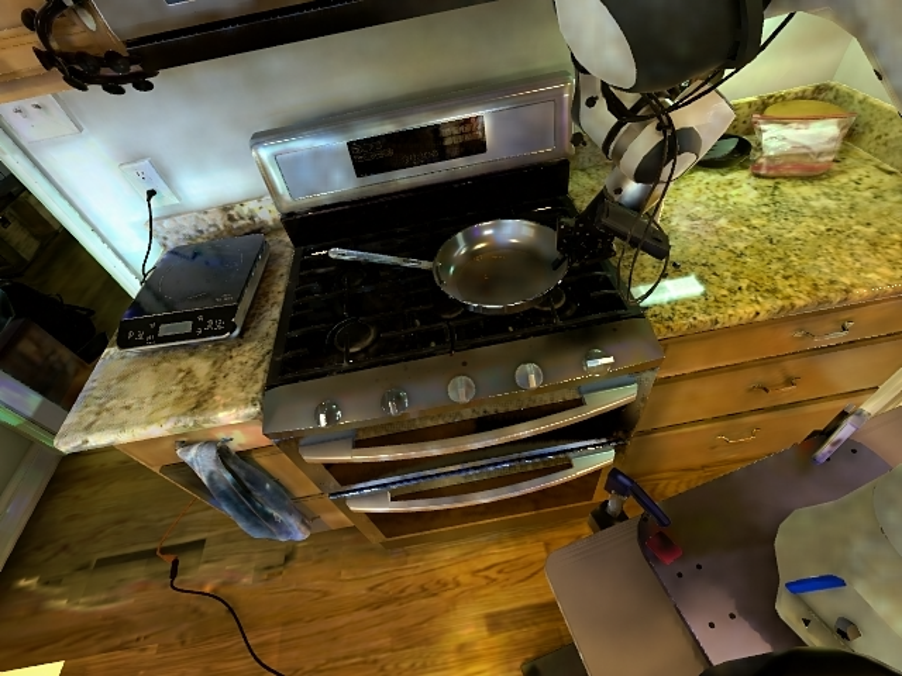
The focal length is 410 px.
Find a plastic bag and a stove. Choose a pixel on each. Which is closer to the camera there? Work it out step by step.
Plastic bag: pixel (805, 158), depth ≈ 101.0 cm
Stove: pixel (283, 327), depth ≈ 91.2 cm
Comparison: 91.2 < 101.0
Closer: stove
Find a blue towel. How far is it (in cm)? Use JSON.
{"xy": [285, 517], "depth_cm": 109.0}
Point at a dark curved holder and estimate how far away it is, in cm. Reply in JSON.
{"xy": [51, 54], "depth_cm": 58.8}
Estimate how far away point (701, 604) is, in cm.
45.3
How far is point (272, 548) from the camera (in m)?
1.51
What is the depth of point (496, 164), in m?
1.01
